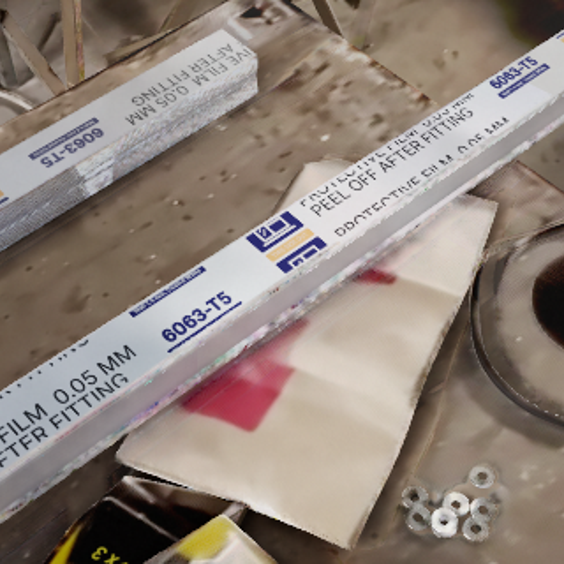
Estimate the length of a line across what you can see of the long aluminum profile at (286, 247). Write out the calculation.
Actual span ≈ 6.8 cm
Edge pixels: (268, 220), (318, 296)
Span in the image = √((318 - 268)² + (296 - 220)²) = 91 px
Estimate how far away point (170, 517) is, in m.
0.691
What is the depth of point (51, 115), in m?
0.922
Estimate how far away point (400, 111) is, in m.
0.932
